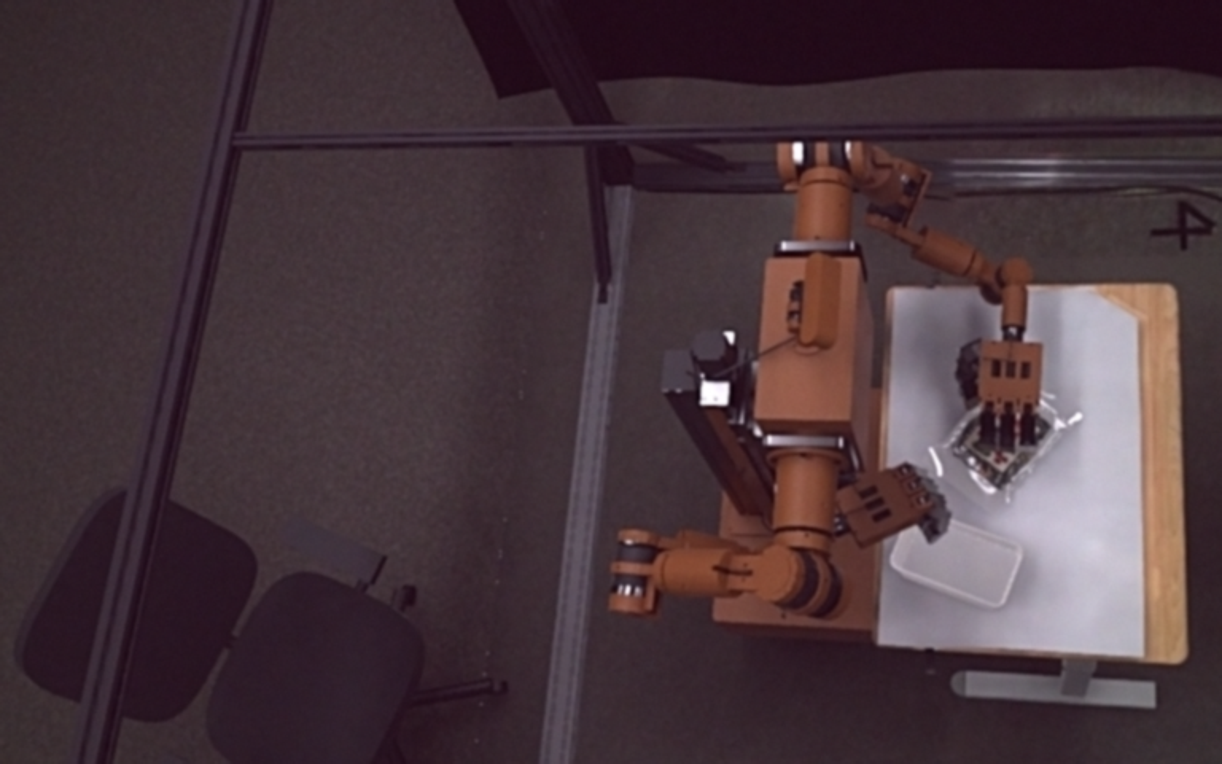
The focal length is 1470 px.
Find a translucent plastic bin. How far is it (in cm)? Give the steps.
Position in the image: (944, 564)
Edge pixels: (899, 536), (1013, 580)
Span in the image = sqrt((1013 - 899)^2 + (580 - 536)^2) = 122 px
Actual span ≈ 24.1 cm
Distance from the camera = focal length * actual span / span in the image = 1470 * 24.1 / 122 = 290.4 cm
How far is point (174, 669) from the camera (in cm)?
329.0
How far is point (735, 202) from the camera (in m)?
4.13
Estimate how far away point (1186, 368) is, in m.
3.65
